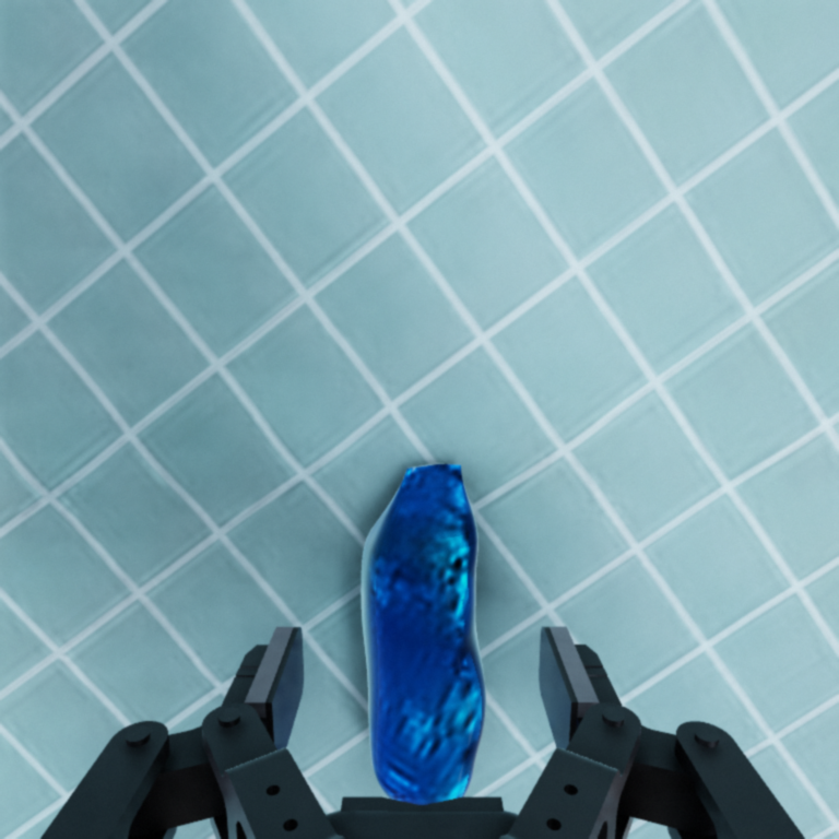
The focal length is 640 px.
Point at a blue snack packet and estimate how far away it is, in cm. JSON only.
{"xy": [425, 554], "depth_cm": 19.7}
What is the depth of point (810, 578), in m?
0.233
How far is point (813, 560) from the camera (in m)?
0.231
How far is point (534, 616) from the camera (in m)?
0.236
